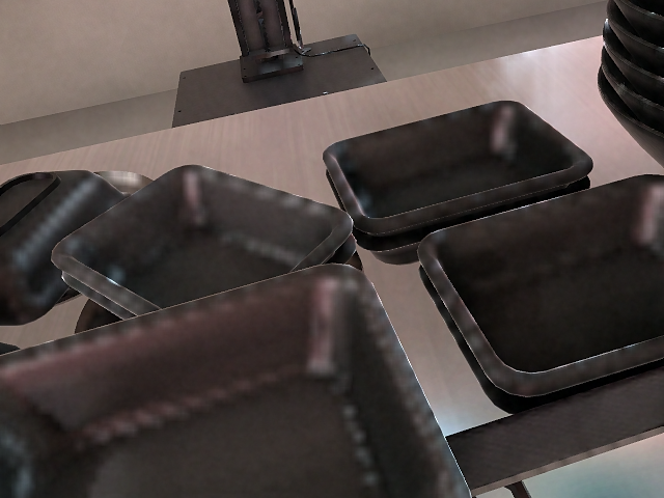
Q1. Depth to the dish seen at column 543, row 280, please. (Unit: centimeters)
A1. Roughly 18.9 cm.

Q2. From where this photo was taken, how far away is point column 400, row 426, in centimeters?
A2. Roughly 9.5 cm.

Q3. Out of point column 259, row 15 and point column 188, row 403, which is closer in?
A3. Point column 188, row 403.

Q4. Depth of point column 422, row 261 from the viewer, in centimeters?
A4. Roughly 17.6 cm.

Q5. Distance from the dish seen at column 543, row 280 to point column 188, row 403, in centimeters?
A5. Roughly 12.4 cm.

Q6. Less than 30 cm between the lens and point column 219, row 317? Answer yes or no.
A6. Yes.

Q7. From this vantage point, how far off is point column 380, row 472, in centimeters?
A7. Roughly 10.5 cm.

